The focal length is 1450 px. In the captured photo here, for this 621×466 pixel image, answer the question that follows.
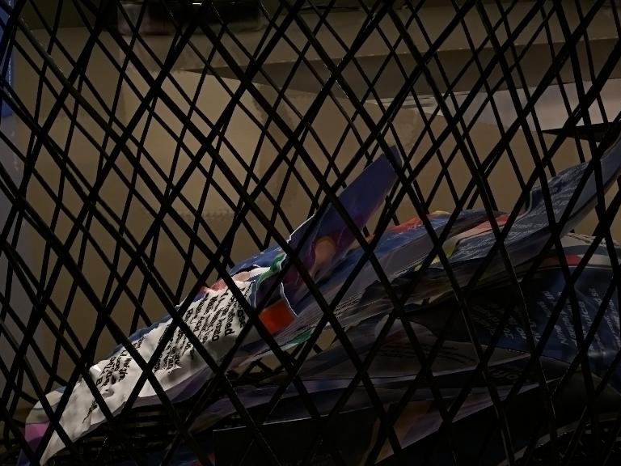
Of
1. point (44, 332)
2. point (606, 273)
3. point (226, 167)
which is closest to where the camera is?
point (226, 167)

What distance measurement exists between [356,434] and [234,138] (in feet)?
1.80

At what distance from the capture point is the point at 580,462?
0.949 feet

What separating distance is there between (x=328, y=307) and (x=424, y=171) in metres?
0.45

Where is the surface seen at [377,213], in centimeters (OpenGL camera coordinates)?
(2.6, 0.7, -55.9)

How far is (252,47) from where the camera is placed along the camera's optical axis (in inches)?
54.95

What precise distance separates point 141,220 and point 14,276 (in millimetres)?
95

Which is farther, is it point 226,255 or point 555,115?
point 555,115

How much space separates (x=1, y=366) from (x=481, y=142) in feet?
1.51

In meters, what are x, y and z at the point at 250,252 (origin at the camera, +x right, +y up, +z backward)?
(-0.021, -0.007, -0.497)

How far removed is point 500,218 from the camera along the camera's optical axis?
268mm

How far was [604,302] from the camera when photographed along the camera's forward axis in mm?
229

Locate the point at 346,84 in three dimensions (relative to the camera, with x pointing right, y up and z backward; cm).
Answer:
(0.5, 1.9, -19.1)

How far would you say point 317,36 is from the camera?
1525 millimetres

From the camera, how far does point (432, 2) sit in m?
2.03

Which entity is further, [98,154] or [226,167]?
[98,154]

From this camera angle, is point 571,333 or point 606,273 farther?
point 606,273

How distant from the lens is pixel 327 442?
0.22 metres

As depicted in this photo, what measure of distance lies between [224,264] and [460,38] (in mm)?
1125

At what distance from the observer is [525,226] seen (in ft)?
0.78

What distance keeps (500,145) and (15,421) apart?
148mm

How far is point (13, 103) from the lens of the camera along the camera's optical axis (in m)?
0.20

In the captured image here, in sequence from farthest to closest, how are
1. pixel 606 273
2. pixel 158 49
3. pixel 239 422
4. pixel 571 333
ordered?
1. pixel 158 49
2. pixel 239 422
3. pixel 606 273
4. pixel 571 333
